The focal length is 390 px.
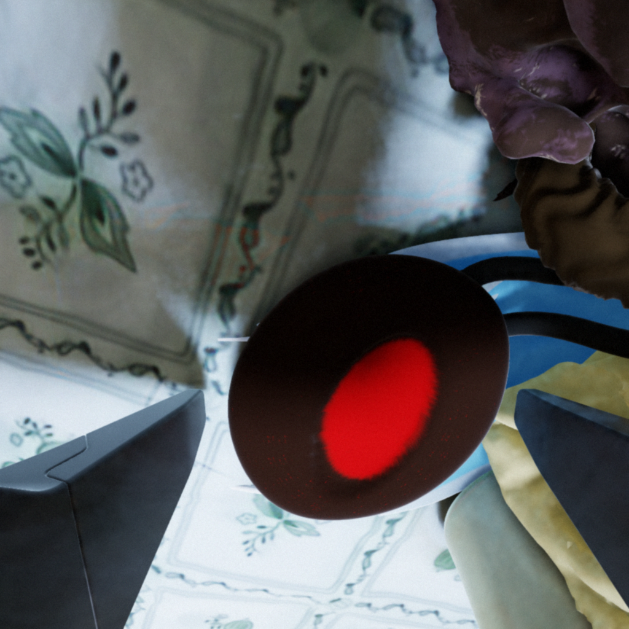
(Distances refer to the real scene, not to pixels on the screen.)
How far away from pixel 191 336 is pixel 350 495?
0.215 feet

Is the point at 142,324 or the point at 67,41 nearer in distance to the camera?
the point at 67,41

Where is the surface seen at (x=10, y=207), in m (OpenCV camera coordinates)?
(-0.074, -0.026, 0.095)

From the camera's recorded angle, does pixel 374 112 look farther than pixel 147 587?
No

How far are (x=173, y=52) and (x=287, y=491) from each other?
11.1 cm

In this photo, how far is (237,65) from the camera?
7.8 cm

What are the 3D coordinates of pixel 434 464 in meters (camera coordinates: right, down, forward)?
(0.033, 0.041, 0.107)

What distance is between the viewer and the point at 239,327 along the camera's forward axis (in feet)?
0.353

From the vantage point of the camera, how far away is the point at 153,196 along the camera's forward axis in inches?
3.62

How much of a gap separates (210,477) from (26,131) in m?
0.113

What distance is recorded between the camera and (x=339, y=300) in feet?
0.265

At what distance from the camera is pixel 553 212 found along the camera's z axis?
0.070 m

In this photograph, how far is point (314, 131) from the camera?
0.085 m

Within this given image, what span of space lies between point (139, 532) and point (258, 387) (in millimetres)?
37

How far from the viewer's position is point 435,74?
0.081m

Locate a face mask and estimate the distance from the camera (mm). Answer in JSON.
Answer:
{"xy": [606, 333], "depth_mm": 88}

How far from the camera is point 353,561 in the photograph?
0.167m

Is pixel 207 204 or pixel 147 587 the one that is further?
pixel 147 587
